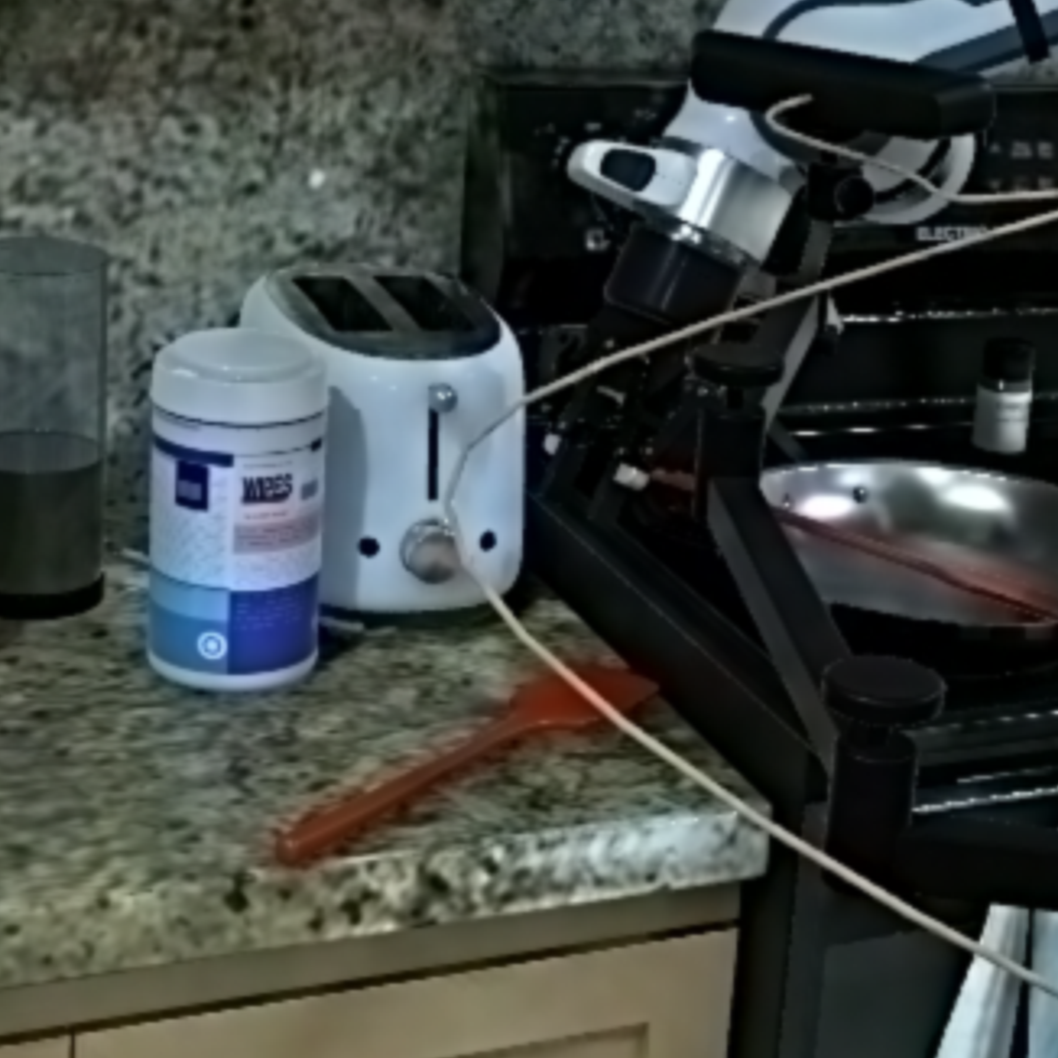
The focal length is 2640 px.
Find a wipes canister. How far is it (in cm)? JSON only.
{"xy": [228, 430], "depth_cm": 159.5}
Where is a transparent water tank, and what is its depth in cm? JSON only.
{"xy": [30, 387], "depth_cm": 167.8}
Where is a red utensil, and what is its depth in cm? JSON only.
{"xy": [313, 835], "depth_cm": 145.0}
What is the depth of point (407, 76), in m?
1.951
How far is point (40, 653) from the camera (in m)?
1.679
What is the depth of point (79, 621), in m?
1.735
